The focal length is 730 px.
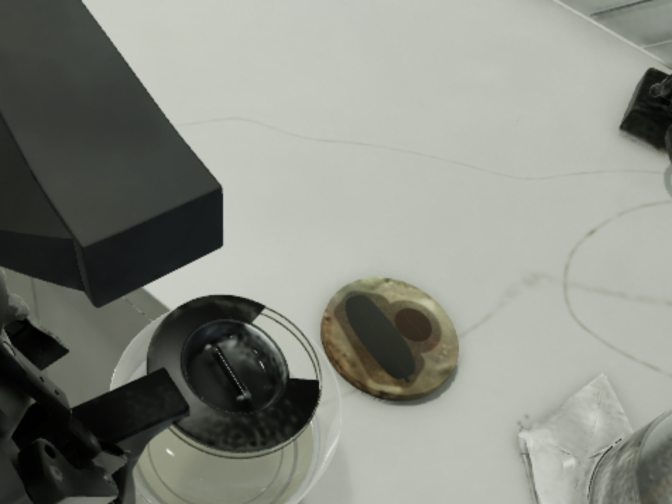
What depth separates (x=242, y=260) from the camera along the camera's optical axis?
540 mm

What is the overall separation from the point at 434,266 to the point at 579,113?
0.286 metres

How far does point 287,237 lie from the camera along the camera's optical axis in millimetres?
565

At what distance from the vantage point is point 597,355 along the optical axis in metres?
0.565

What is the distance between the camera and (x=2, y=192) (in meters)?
0.162

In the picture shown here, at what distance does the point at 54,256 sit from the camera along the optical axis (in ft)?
0.520

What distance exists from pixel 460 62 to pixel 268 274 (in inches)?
14.14

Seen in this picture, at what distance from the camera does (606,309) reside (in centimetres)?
59.7

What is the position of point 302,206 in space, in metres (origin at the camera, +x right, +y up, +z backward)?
(-0.028, 0.035, -0.590)

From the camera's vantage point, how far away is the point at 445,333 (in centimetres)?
52.9

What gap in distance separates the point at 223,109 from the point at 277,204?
11.5 centimetres

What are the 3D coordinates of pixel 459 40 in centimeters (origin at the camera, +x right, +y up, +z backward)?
(12.7, 21.9, -79.9)

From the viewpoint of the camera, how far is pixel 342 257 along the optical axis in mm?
565

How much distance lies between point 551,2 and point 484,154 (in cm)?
31.2
